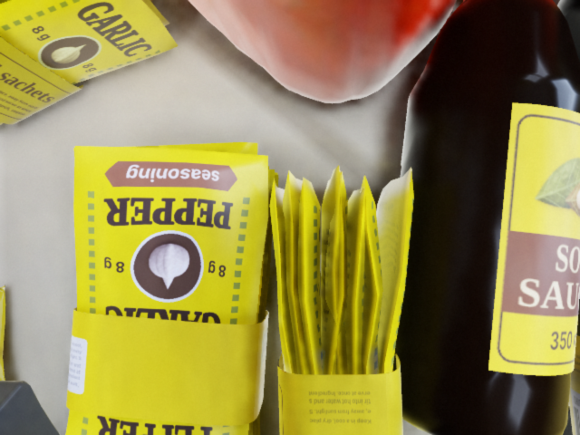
Tell me the distance from the viewpoint to the surface at 536,379. Roughly is fine. Tell me briefly. Answer: Looks like 5 inches.
distance camera the surface at 318,72
Roughly is fine. Tell me briefly. Answer: About 6 inches from the camera.
Which is at less depth: the surface at 497,66 or the surface at 156,288? Tell me briefly. Answer: The surface at 497,66, it seems.
How much distance separates the camera from the surface at 405,14? Roughly is fine. Tell me briefly. Answer: 4 inches.
What's the distance to the surface at 420,192 from the camera position? Roughly is fine. Tell me briefly. Answer: Looks like 6 inches.
The surface at 318,49 — depth? Roughly is fine. Tell me briefly. Answer: Roughly 5 inches from the viewpoint.
How far is it from the surface at 318,49 over to the surface at 536,379? Roughly is fine. Tell me briefly. Answer: ~4 inches
